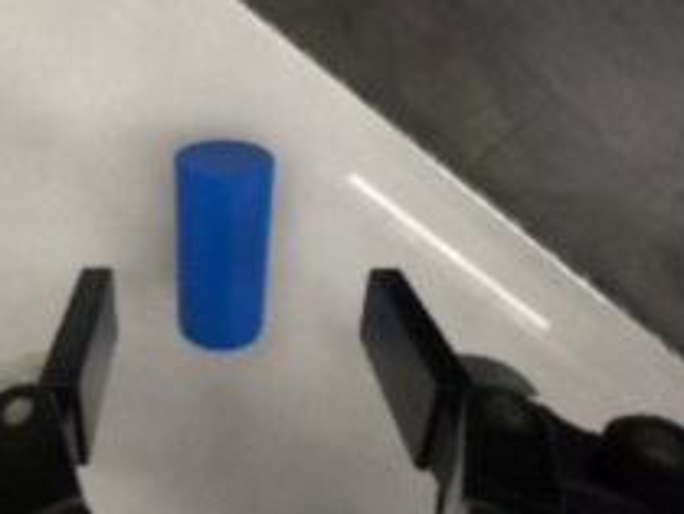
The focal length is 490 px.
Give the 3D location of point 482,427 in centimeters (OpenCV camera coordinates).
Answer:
(1.7, 2.4, 8.8)

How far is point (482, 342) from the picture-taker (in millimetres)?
222

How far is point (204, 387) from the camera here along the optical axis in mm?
203

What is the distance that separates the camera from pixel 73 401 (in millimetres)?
80

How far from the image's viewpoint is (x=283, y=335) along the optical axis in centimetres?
19.7

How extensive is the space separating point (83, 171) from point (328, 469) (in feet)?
0.57

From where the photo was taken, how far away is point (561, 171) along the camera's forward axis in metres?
1.25

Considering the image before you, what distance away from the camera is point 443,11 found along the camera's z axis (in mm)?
978

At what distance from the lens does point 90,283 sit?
100mm

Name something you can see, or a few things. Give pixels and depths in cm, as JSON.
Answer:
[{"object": "blue cylinder", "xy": [217, 260], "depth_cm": 13.8}]

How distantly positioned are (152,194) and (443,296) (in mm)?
113

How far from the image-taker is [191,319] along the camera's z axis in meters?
0.15

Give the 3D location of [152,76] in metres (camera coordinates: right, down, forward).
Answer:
(-0.059, -0.055, 0.132)
